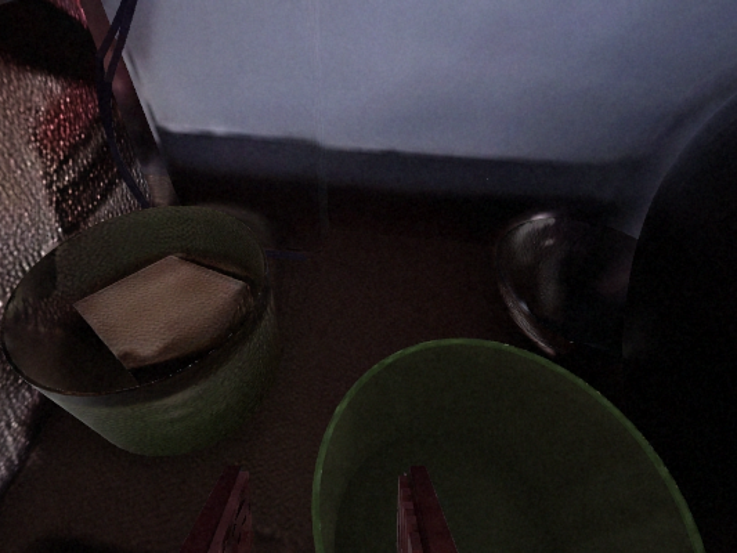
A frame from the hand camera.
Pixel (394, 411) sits 7 inches from the camera.
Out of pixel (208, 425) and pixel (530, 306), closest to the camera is pixel (208, 425).
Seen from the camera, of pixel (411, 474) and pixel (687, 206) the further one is pixel (687, 206).
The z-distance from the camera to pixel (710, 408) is 5 inches.
